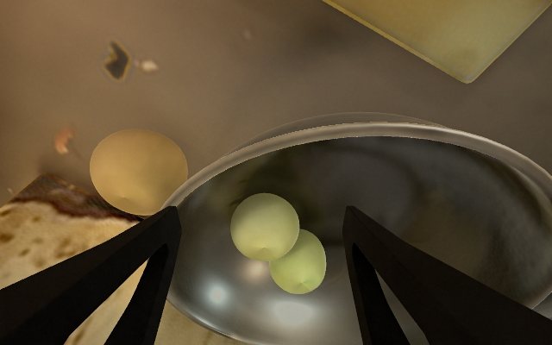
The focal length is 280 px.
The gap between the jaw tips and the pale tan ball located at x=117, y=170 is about 11.7 cm.
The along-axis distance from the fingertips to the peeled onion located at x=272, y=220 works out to 7.2 cm.
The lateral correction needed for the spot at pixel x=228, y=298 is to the left.
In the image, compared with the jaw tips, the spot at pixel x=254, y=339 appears lower.
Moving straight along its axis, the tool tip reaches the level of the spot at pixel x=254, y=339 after 5.5 cm.
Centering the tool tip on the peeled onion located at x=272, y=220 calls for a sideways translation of 0.3 cm to the right.
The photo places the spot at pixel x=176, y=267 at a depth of 22.0 cm.
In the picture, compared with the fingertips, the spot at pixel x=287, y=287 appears lower.
